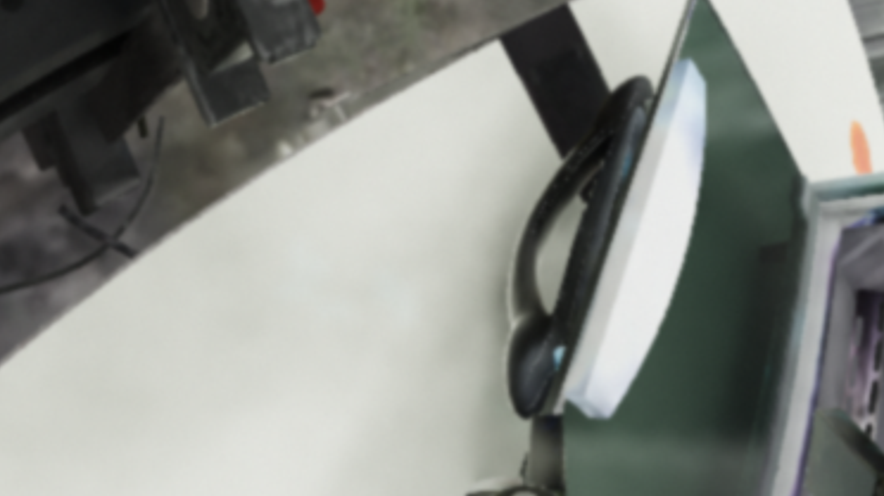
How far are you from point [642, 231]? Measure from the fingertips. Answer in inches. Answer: 2.5 in.
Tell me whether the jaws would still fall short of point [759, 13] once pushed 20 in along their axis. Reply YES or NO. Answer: NO.
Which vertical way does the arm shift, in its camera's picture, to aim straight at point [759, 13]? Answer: Up.
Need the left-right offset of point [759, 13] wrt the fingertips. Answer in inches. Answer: Right: 4.3 in.
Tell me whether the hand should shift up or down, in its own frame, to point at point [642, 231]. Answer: Up.
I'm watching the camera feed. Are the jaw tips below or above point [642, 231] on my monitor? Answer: Below.
